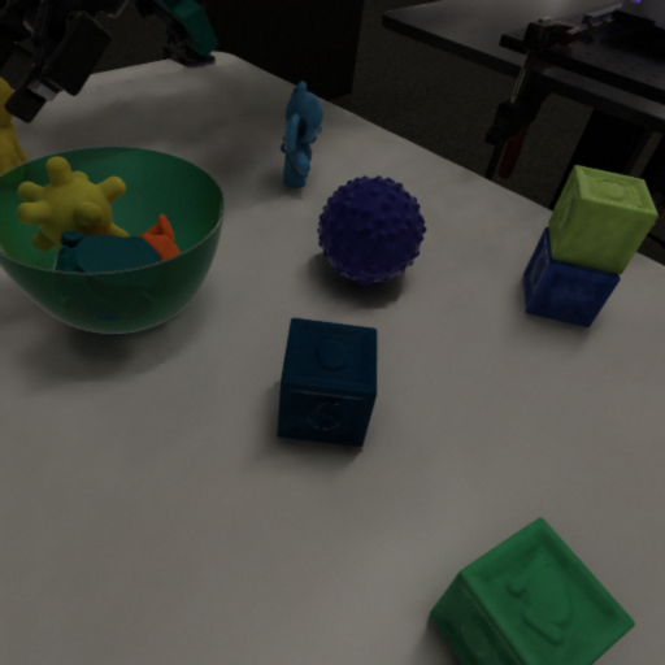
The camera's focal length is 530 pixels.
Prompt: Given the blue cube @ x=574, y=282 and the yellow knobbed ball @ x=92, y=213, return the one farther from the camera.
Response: The blue cube.

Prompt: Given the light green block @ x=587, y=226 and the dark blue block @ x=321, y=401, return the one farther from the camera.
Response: The light green block.

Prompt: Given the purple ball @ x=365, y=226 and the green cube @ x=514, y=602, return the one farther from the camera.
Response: The purple ball.

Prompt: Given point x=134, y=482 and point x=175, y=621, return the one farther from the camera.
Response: Point x=134, y=482.

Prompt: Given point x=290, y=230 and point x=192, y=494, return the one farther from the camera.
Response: Point x=290, y=230.

